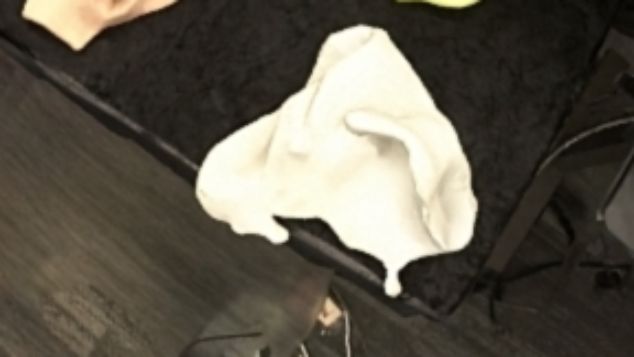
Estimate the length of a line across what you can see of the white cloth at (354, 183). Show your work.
Actual size ≈ 16.4 cm
Opposite edges: (281, 107), (423, 255)
Size in the image = sqrt((423 - 281)^2 + (255 - 107)^2) = 205 px
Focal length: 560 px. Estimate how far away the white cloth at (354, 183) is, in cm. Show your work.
Distance from the camera = focal length * actual size / size in the image = 560 * 16.4 / 205 = 44.8 cm
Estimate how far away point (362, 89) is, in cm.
42.4
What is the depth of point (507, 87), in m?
0.499
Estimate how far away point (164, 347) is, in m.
1.274
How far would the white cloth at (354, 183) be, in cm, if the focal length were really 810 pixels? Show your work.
Distance from the camera = focal length * actual size / size in the image = 810 * 16.4 / 205 = 64.8 cm
